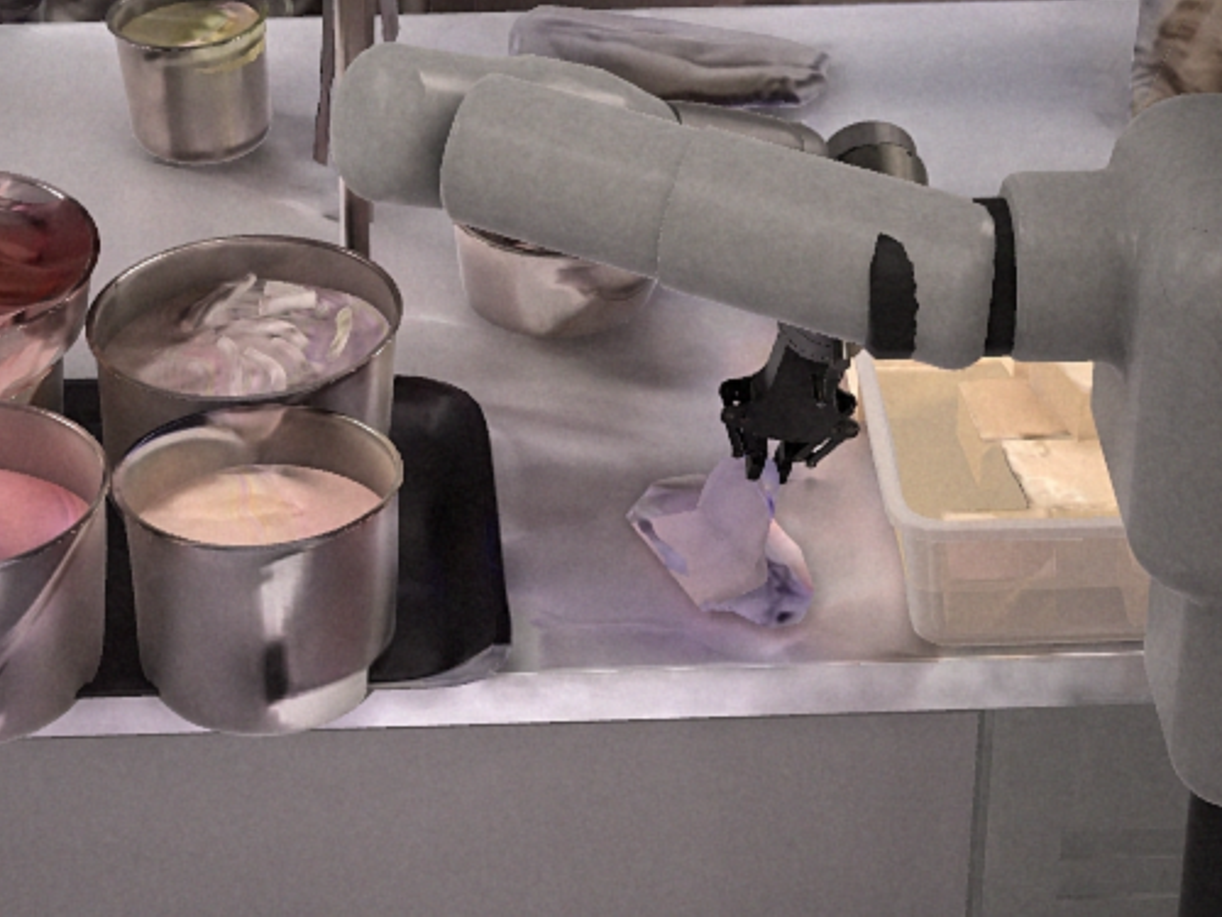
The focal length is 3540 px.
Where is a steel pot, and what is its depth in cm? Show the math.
Position in the image: (267, 627)
Edges: (132, 569), (397, 569)
Size in the image = 397 - 132 = 265 px
Physical size: about 16.1 cm
Depth = focal length * physical size / size in the image = 3540 * 16.1 / 265 = 215.1 cm
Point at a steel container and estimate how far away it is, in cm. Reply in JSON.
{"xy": [191, 125], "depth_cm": 275.8}
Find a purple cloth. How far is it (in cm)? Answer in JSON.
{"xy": [719, 548], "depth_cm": 231.2}
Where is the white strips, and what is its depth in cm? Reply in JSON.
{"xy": [260, 324], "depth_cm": 234.3}
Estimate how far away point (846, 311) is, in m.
1.833
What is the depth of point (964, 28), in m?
2.971
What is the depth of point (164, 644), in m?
2.148
